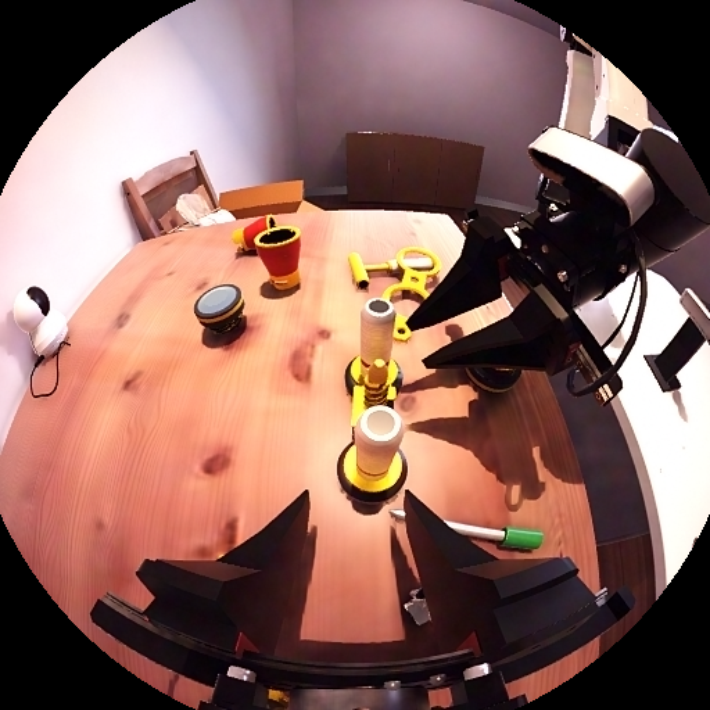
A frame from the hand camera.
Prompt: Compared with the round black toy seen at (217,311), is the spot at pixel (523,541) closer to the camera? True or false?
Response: true

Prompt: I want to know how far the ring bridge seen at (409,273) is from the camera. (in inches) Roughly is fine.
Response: Close to 11 in.

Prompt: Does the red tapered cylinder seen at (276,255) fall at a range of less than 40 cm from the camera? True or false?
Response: true

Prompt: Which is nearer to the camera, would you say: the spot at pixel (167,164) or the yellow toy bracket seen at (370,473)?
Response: The yellow toy bracket seen at (370,473), it seems.

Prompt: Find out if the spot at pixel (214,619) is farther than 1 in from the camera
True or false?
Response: true

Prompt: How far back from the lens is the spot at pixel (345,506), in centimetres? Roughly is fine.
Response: It's roughly 15 cm from the lens.

